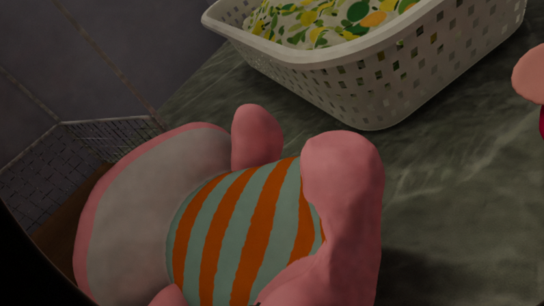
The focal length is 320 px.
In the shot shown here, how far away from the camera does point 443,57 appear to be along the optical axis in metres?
0.222

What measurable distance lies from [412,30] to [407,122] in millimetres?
89

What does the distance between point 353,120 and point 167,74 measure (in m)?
0.380

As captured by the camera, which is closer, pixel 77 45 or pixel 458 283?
pixel 458 283

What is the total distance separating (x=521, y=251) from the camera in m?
0.149

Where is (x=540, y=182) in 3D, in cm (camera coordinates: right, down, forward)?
(14.7, 1.6, 16.6)

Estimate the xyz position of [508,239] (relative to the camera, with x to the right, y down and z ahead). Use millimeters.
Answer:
(120, 44, 155)

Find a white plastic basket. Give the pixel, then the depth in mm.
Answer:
(484, 23), 223 mm

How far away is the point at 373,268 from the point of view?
125 mm

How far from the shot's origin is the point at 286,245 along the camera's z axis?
0.390 ft

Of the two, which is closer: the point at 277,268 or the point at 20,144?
the point at 277,268

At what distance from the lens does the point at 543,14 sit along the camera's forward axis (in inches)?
10.18

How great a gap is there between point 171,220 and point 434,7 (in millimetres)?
178

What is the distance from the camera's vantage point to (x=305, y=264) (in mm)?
111

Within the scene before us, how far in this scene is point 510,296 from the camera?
0.458 feet

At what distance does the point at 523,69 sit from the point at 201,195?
0.512ft

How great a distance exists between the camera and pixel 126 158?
0.175 meters

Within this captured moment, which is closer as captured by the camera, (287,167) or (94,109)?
(287,167)
